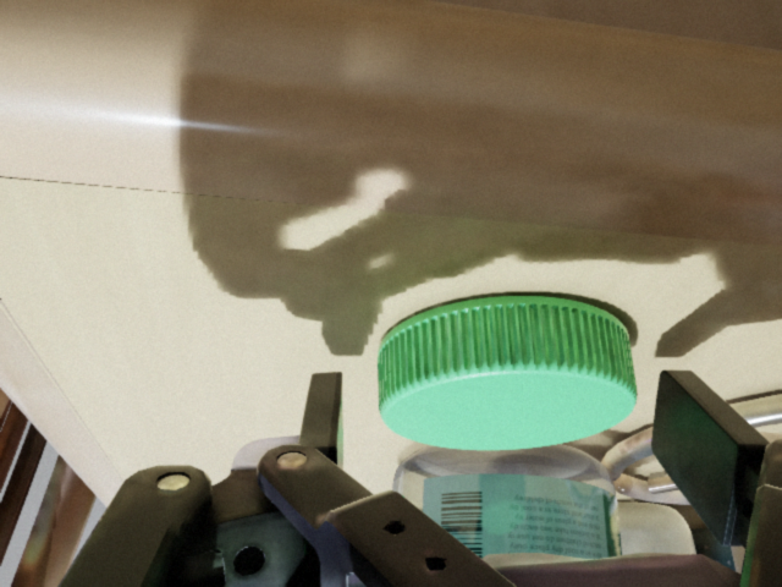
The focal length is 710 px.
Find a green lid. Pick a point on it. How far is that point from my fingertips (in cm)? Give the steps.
Where the fingertips would meet: pixel (493, 394), depth: about 17.5 cm
Green lid: pixel (460, 355), depth: about 14.6 cm
Ahead = object depth - fingertip depth = 14.6 - 17.5 = -2.9 cm
Right of the fingertips: about -1.1 cm
Down from the fingertips: about -1.2 cm
Straight-line distance = sqrt(ahead^2 + right^2 + down^2) = sqrt((-2.9)^2 + (-1.1)^2 + (-1.2)^2) = 3.3 cm
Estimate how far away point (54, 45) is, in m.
0.099
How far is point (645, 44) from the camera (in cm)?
11.7
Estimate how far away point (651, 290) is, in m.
0.149
